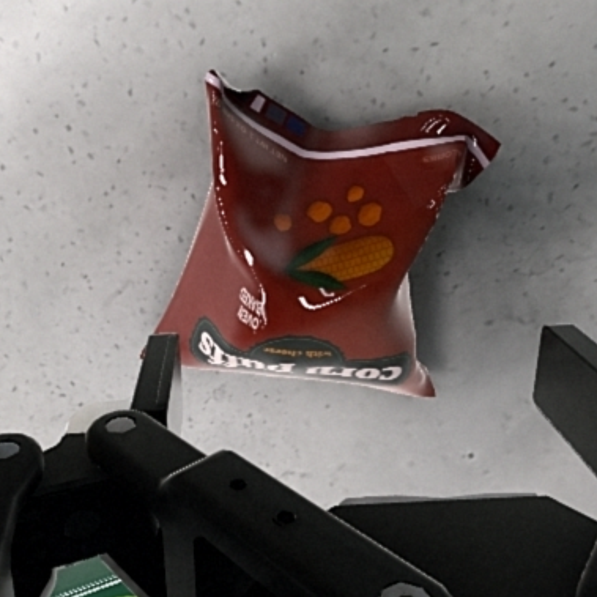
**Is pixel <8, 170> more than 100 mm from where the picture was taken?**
Yes.

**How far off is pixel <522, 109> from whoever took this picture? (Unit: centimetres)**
29.8 cm.

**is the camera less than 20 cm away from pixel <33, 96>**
No.

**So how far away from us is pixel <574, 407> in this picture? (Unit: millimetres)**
150 mm.

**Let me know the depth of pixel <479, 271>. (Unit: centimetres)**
32.3 cm.

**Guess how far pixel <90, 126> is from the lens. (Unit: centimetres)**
27.9 cm.

